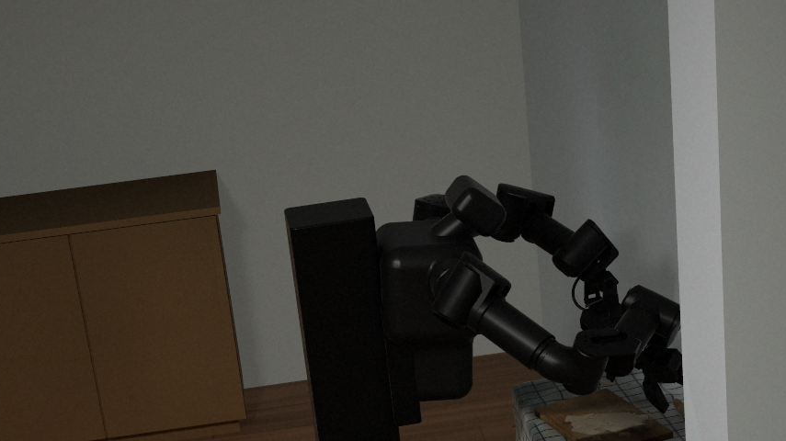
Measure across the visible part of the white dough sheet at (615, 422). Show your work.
True size ≈ 16.6 cm
Opposite edges: (571, 425), (644, 421)
Size in pixels = sqrt((644 - 571)^2 + (425 - 421)^2) = 73 px
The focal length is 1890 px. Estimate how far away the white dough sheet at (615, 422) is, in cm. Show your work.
Depth = focal length * true size / size in pixels = 1890 * 16.6 / 73 = 429.8 cm
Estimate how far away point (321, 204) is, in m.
4.082
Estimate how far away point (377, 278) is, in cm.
403.1
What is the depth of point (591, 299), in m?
4.499
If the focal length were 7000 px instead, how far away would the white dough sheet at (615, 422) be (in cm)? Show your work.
Depth = focal length * true size / size in pixels = 7000 * 16.6 / 73 = 1591.8 cm
